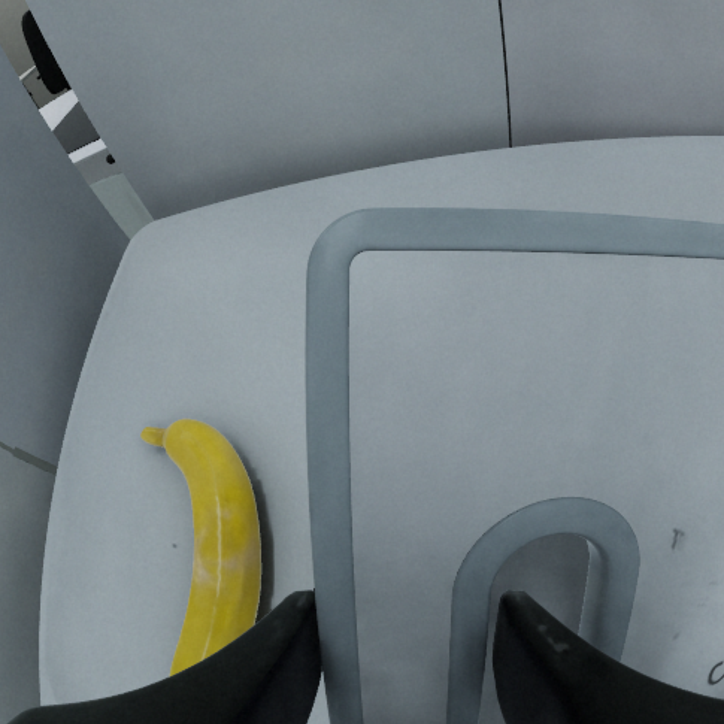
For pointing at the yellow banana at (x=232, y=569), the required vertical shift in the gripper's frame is down.
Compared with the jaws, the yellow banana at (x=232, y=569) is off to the left.
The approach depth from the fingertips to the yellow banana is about 9.3 centimetres.
